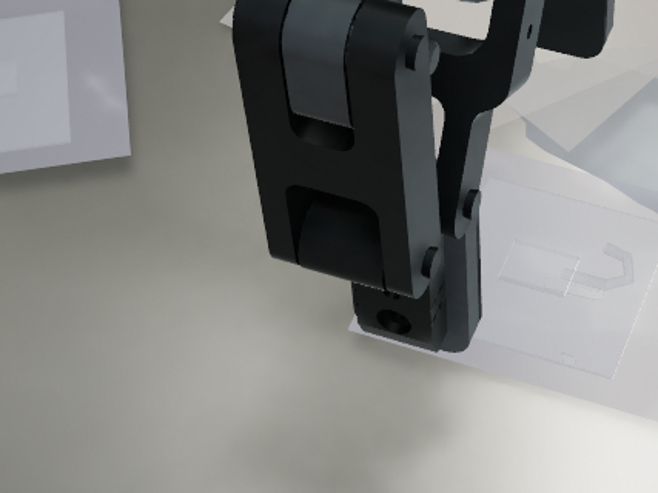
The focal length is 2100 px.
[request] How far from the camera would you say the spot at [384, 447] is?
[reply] 40.5 cm.
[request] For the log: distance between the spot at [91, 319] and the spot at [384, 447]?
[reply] 6.9 cm.
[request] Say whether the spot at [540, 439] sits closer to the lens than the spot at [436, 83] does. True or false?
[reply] False.
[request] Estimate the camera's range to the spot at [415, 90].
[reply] 29.1 cm.
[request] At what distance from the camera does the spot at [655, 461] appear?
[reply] 39.9 cm.
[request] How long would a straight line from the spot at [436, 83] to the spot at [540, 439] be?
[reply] 10.2 cm.
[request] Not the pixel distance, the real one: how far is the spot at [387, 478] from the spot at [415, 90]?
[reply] 12.8 cm.
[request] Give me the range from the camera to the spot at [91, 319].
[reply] 43.0 cm.
